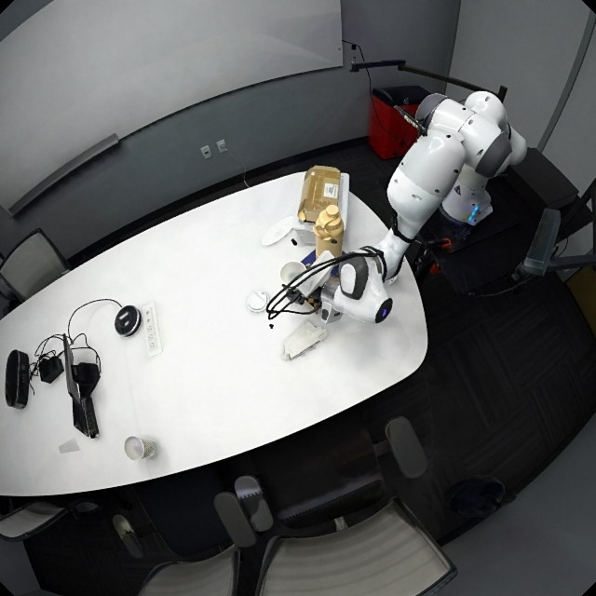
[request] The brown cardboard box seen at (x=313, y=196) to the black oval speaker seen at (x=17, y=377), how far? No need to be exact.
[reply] It's about 171 cm.
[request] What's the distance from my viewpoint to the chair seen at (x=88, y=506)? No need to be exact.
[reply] About 94 cm from the camera.
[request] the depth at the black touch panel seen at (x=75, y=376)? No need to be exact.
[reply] I'd estimate 87 cm.
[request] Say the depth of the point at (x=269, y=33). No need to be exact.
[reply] 130 cm from the camera.
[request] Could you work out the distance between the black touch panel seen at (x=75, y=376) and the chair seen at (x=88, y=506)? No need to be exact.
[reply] It comes to 85 cm.
